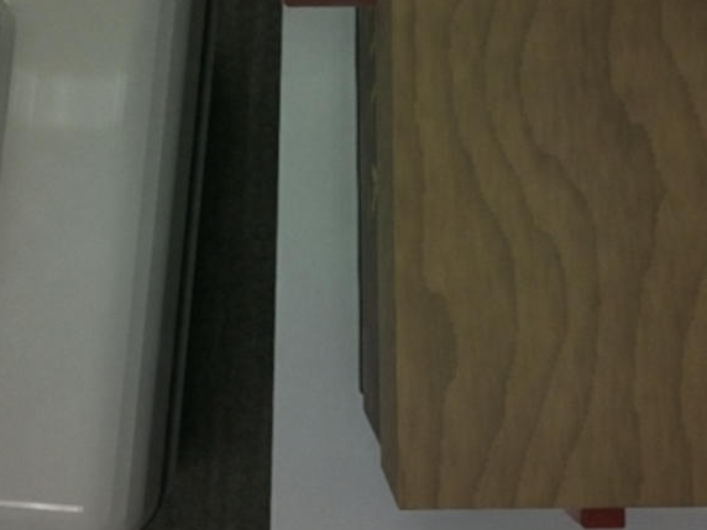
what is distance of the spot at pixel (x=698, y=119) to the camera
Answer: Estimated at 14.9 cm.
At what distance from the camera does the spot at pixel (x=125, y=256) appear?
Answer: I'd estimate 76.6 cm.
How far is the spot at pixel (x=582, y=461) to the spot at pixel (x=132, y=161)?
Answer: About 65.7 cm apart.
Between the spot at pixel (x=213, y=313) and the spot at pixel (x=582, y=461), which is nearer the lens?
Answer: Looks like the spot at pixel (x=582, y=461).
